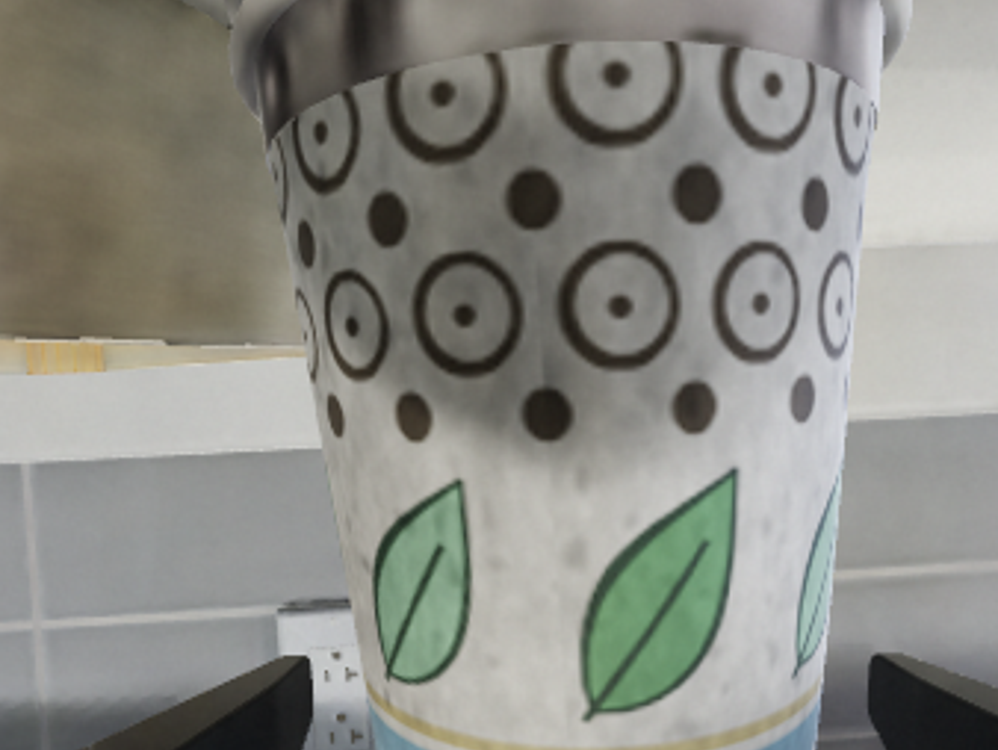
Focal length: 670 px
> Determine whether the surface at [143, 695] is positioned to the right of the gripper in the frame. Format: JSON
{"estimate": false}
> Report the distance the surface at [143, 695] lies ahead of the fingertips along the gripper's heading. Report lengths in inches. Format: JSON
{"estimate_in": 11.1}
